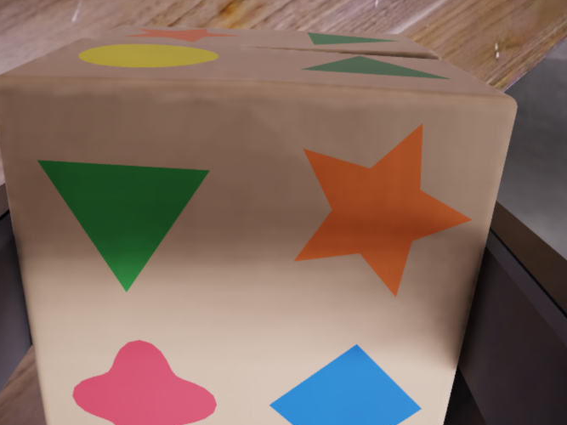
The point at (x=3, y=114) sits 0.051 m from the camera.
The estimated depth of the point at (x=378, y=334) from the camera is 0.062 m.
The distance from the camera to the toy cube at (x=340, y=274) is 0.058 m.
